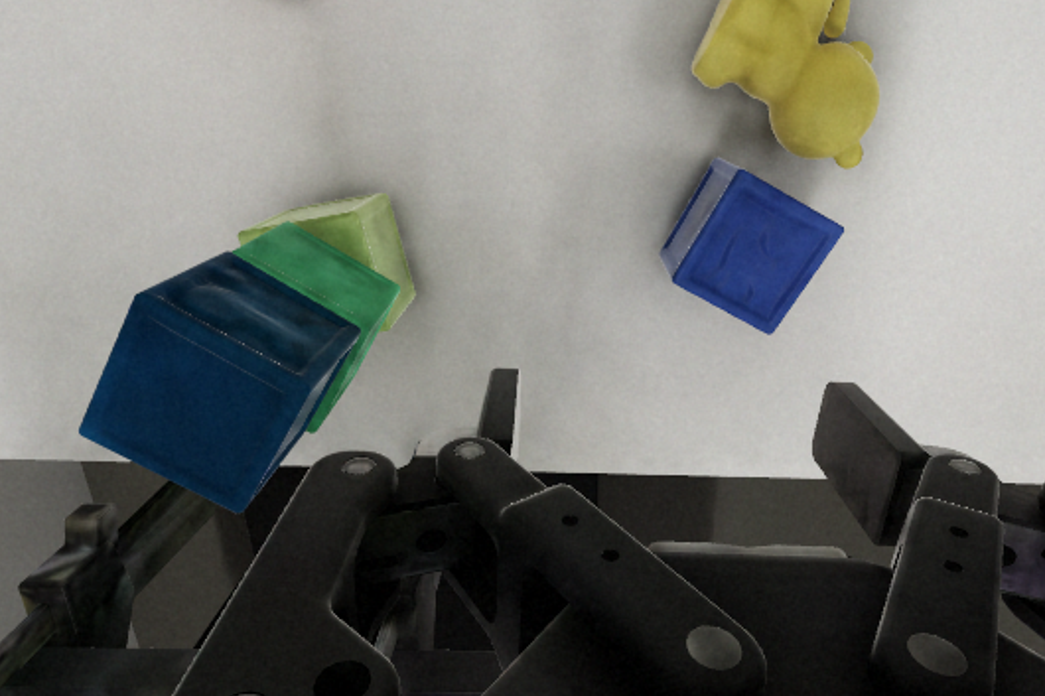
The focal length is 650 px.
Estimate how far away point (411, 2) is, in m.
0.292
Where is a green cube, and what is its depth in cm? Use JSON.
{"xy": [308, 263], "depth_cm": 25.7}
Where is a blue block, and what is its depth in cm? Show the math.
Pixel: (754, 253)
Endpoints: (715, 305), (780, 191)
Size in the image = √((780 - 715)² + (305 - 191)²) = 131 px
Real size ≈ 5.4 cm
Depth = focal length · real size / size in the image = 650 · 5.4 / 131 = 26.8 cm
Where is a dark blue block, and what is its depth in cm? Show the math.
Pixel: (174, 413)
Endpoints: (157, 473), (270, 276)
Size in the image = √((270 - 157)² + (473 - 276)²) = 227 px
Real size ≈ 7.4 cm
Depth = focal length · real size / size in the image = 650 · 7.4 / 227 = 21.2 cm
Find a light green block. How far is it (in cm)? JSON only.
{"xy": [328, 221], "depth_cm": 27.7}
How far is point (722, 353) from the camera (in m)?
0.356
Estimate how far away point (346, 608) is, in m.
0.092
